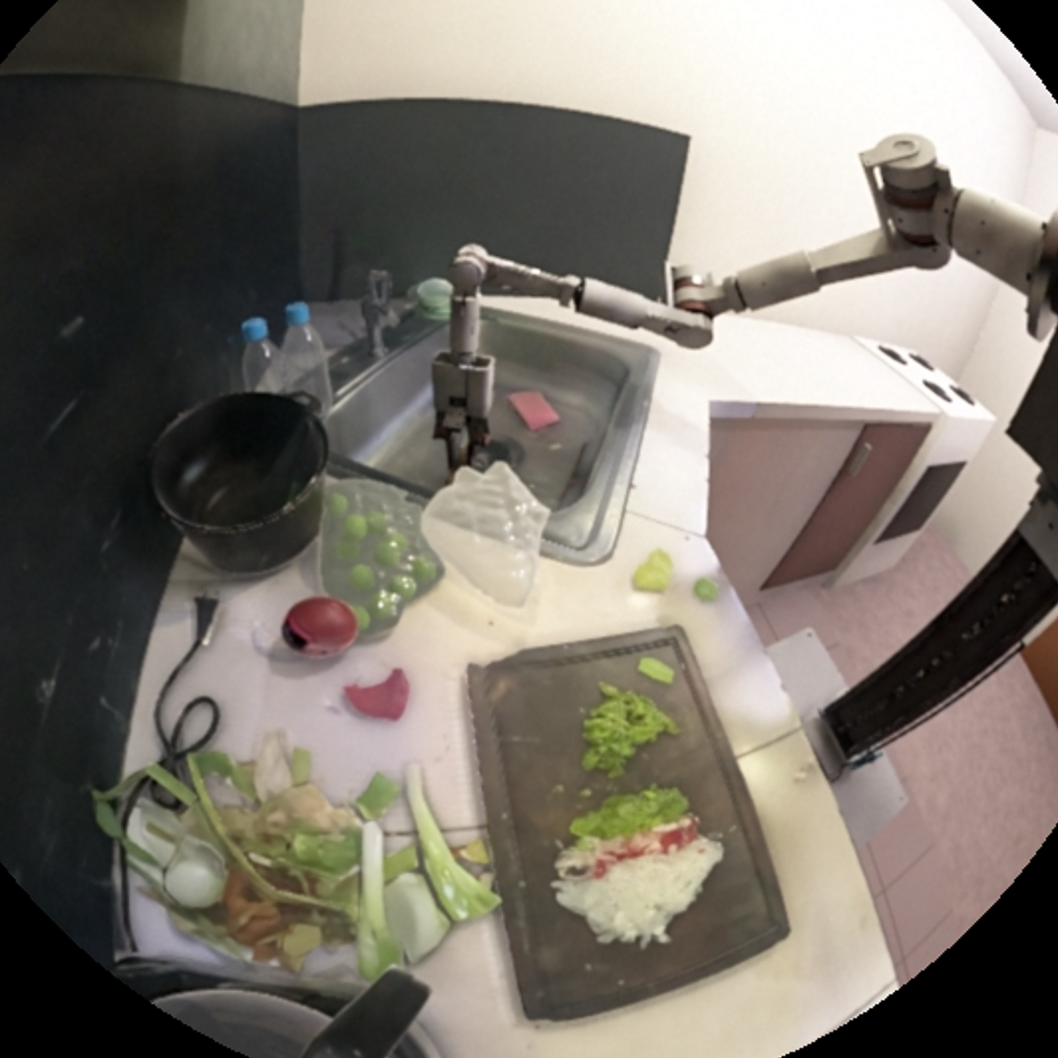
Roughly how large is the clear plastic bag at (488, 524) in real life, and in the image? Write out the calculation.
Actual size ≈ 12.2 cm
Opposite edges: (448, 487), (536, 569)
Size in pixels = √((536 - 448)² + (569 - 487)²) = 120 px
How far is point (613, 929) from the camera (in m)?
0.18
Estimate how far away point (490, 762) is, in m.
0.29
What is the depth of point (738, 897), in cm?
19.1
